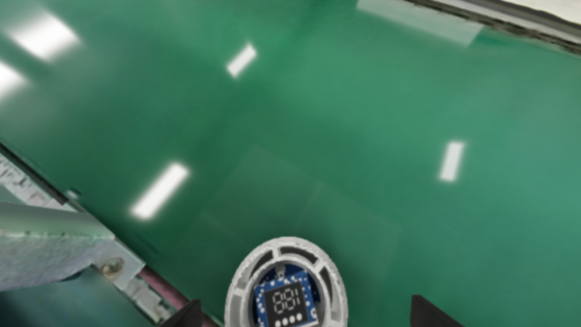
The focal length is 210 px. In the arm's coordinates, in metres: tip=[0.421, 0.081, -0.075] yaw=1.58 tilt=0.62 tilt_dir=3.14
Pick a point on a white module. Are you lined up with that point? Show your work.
White module: at (277, 279)
Spot straight below the gripper: (304, 303)
Error right in the picture ≈ -0.012 m
Error up in the picture ≈ 0.009 m
Picture right, in the arm's axes = (cos(yaw), sin(yaw)) = (cos(1.58), sin(1.58)) = (-0.009, 1.000)
Picture up, in the arm's axes = (-sin(yaw), cos(yaw)) = (-1.000, -0.009)
Move = error right * picture right + error up * picture up = -0.012 * (-0.009, 1.000) + 0.009 * (-1.000, -0.009) = (-0.009, -0.012) m
Target = tip + move = (0.421, 0.081) + (-0.009, -0.012) = (0.412, 0.069) m
Length of the move = sqrt((-0.009)^2 + (-0.012)^2) = 0.015 m
Lined up (within 0.02 m)? 0.015 < 0.02, so yes
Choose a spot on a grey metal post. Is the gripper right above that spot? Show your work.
Grey metal post: at (36, 237)
Spot straight below the gripper: (304, 303)
Error right in the picture ≈ -0.130 m
Error up in the picture ≈ 0.027 m
Picture right, in the arm's axes = (cos(yaw), sin(yaw)) = (cos(1.58), sin(1.58)) = (-0.009, 1.000)
Picture up, in the arm's axes = (-sin(yaw), cos(yaw)) = (-1.000, -0.009)
Move = error right * picture right + error up * picture up = -0.130 * (-0.009, 1.000) + 0.027 * (-1.000, -0.009) = (-0.026, -0.130) m
Target = tip + move = (0.421, 0.081) + (-0.026, -0.130) = (0.395, -0.049) m
Length of the move = sqrt((-0.026)^2 + (-0.130)^2) = 0.133 m
Lined up (within 0.02 m)? 0.133 >= 0.02, so no
